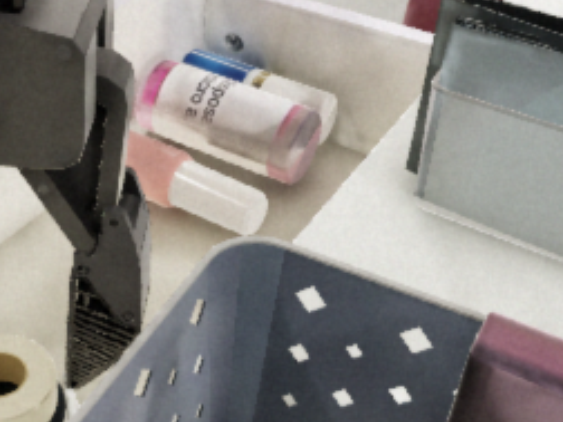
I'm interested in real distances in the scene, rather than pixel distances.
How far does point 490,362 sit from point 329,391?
5.8 cm

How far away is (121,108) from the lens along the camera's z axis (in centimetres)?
28.9

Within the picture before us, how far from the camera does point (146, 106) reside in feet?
1.936

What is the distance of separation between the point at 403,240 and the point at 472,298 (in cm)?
3.3

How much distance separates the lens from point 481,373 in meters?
0.192

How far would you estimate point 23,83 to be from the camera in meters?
0.263

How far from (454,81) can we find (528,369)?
0.155 metres

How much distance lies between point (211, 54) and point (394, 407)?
1.419 feet

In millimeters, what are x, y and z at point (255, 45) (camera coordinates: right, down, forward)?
(-17, -110, 633)

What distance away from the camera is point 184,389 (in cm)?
22.5

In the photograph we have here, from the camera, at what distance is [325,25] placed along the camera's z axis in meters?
0.602

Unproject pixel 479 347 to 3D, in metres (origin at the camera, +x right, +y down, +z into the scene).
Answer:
(0.038, 0.026, 0.194)

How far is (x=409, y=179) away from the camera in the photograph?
375 mm

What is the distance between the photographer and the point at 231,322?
0.236m

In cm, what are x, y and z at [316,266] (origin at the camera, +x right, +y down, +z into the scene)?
(0.8, 1.3, 22.5)

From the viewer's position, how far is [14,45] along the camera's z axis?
0.839 ft
